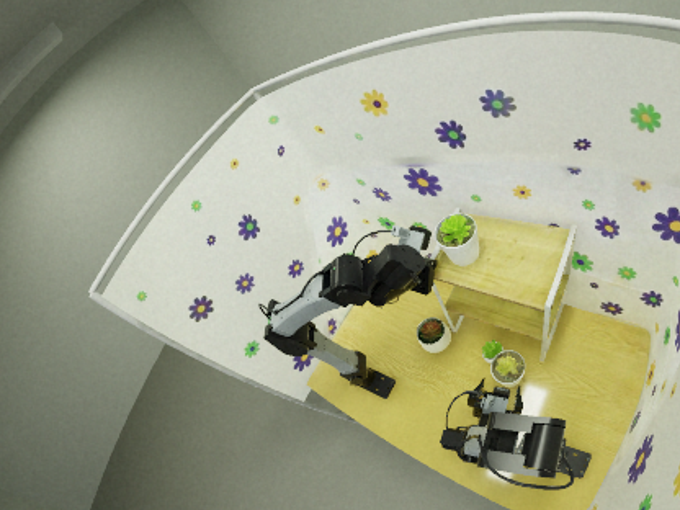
**Report the depth value at the bright green succulent seen at column 448, row 236. (Unit: cm)**
64.7

**Check which of the red green succulent seen at column 433, row 327 and the pale green succulent seen at column 509, row 368 is farther from the camera.**
red green succulent

**Of the spot at column 509, row 358 and the spot at column 541, row 433, which has the smaller depth?**
spot at column 541, row 433

**The spot at column 484, row 20 vs the spot at column 412, row 479, which is nearer the lens?**
spot at column 484, row 20

**Would you say the spot at column 491, row 226 or the spot at column 252, row 433 is farther from the camera?**
spot at column 252, row 433

**How long would a straight line from the spot at column 541, row 433 to the spot at column 509, row 358 be? (Unit: cm)**
39.3

**How far from the camera would you say the spot at column 281, row 411 is? (Unit: cm)**
195.9

